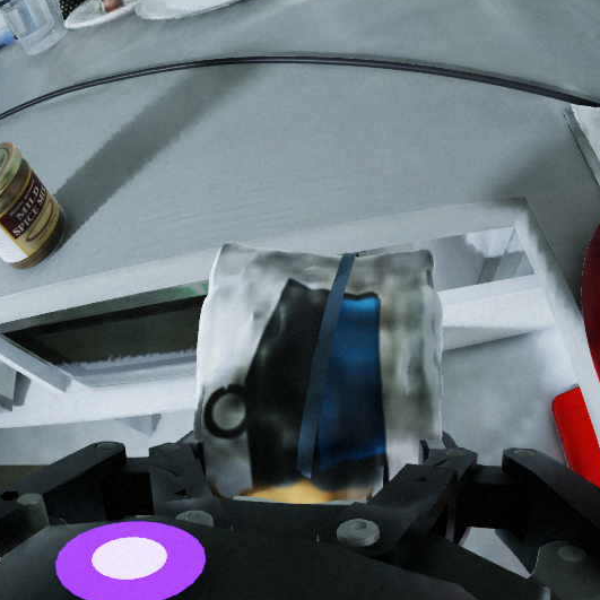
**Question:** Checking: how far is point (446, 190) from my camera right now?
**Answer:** 31.1 cm

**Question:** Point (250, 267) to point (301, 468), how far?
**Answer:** 7.1 cm

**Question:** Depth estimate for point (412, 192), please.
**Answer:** 31.4 cm

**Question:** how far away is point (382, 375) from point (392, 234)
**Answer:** 21.4 cm

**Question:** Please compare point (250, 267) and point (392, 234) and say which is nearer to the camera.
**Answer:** point (250, 267)

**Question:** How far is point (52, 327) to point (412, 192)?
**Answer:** 46.6 cm

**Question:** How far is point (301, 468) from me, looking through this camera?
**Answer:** 12.2 cm

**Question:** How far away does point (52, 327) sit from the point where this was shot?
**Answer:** 50.5 cm

